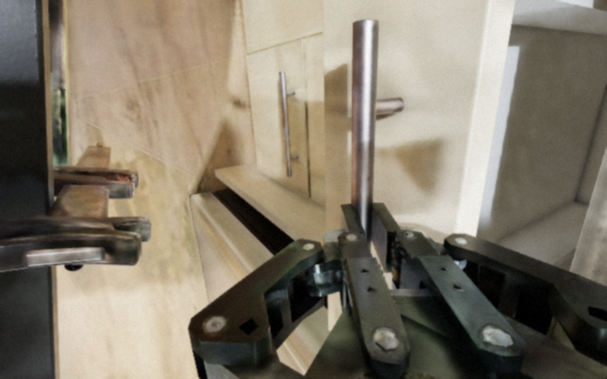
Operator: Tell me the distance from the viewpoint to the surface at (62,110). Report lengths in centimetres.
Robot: Maybe 62.6 centimetres.
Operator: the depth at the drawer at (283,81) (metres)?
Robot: Maybe 0.558 metres.
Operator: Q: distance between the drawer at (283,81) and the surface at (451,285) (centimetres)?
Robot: Looks like 53.0 centimetres.
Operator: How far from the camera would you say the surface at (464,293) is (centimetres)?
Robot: The depth is 8.5 centimetres.
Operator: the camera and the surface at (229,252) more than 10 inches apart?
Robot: Yes.
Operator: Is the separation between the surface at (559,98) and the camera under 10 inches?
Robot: No.
